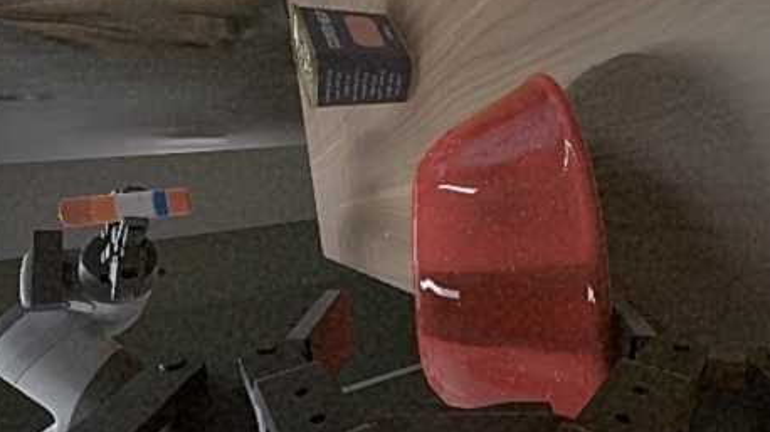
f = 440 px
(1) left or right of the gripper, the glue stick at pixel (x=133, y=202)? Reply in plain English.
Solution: I'd say left.
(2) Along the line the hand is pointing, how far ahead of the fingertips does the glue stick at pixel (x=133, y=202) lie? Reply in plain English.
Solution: 10.7 in in the pointing direction.
